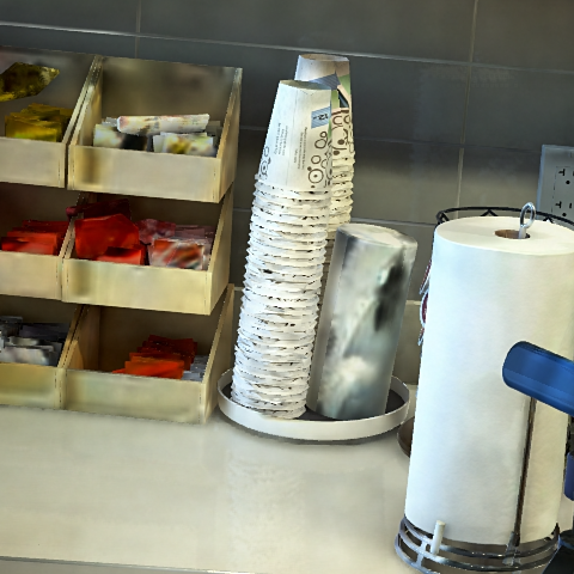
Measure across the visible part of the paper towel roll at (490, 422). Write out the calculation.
Real size ≈ 31.1 cm
Edge pixels: (477, 544), (512, 217)
Apparent size = √((512 - 477)² + (544 - 217)²) = 329 px
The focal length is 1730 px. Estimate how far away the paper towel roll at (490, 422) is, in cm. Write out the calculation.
Distance = focal length × real size / apparent size = 1730 × 31.1 / 329 = 163.5 cm
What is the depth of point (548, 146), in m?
2.134
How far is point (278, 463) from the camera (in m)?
1.894
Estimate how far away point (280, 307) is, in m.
1.941
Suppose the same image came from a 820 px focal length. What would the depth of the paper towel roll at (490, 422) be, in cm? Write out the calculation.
Distance = focal length × real size / apparent size = 820 × 31.1 / 329 = 77.5 cm
